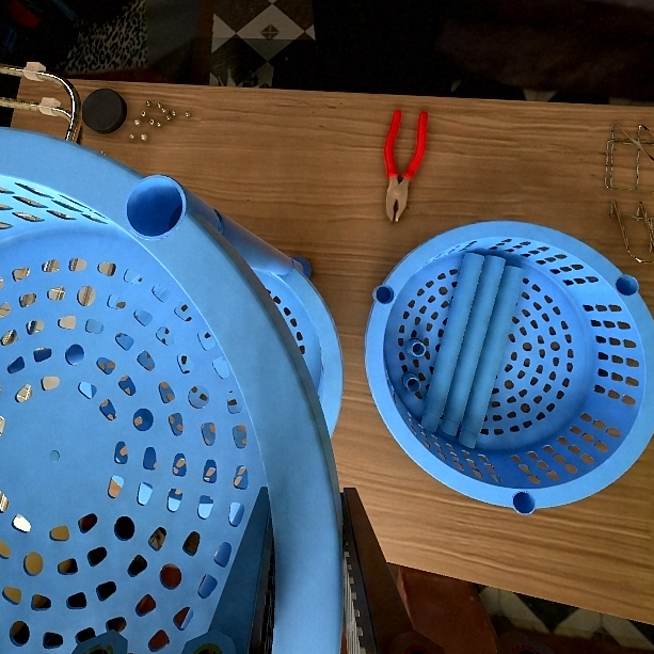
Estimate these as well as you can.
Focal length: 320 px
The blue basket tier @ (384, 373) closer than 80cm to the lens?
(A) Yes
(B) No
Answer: A
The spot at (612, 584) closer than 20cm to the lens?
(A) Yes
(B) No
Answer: B
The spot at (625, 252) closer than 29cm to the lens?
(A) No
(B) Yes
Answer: A
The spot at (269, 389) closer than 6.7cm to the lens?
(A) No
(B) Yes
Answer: A
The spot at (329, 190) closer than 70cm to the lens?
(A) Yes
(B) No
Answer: A
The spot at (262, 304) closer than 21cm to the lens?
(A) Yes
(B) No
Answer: A
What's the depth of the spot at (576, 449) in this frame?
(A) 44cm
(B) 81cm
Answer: A
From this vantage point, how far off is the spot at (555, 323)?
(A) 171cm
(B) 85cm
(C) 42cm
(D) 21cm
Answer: C
